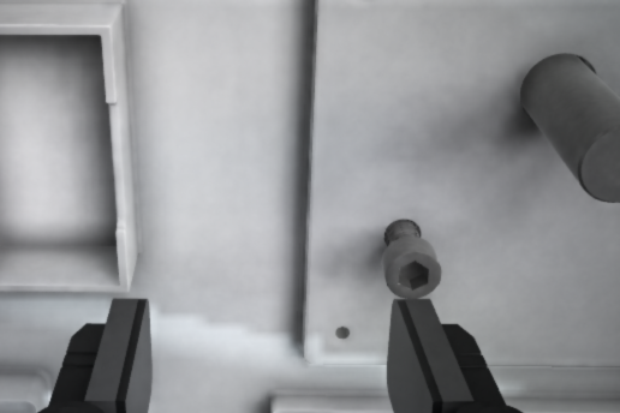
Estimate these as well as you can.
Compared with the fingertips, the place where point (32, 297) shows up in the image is higher.
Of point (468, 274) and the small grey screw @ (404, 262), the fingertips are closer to the small grey screw @ (404, 262).
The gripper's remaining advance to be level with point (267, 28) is 2 inches.
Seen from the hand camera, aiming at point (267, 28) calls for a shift up.
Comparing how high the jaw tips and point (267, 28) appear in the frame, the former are lower.
